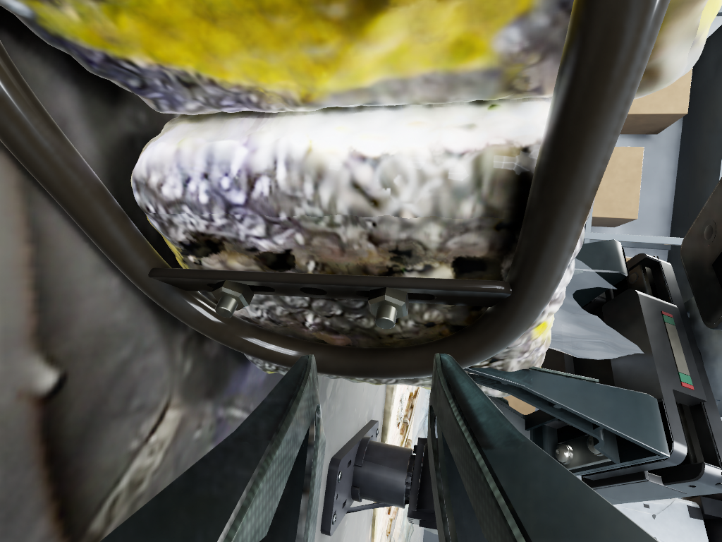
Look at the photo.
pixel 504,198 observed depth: 4 inches.
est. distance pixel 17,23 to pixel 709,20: 6 inches.
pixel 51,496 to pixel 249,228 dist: 4 inches.
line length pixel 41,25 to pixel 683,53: 5 inches.
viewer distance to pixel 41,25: 3 inches.
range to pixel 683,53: 3 inches.
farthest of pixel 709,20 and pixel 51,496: Pixel 51,496.
